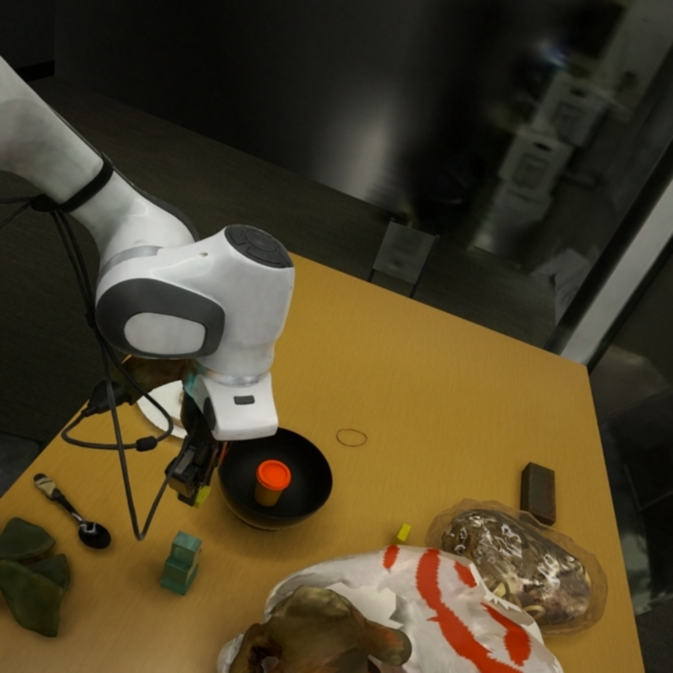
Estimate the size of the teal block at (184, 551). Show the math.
True size: about 3.5 cm
Edges: (180, 561), (191, 535)
Size in pixels = sqrt((191 - 180)^2 + (561 - 535)^2) = 28 px
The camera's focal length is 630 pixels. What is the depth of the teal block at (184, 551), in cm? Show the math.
Depth = focal length * true size / size in pixels = 630 * 3.5 / 28 = 78.8 cm
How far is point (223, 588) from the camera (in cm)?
81.8
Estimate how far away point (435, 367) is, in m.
1.36
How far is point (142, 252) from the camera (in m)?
0.57
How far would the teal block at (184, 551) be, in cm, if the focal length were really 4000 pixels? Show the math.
Depth = focal length * true size / size in pixels = 4000 * 3.5 / 28 = 500.0 cm
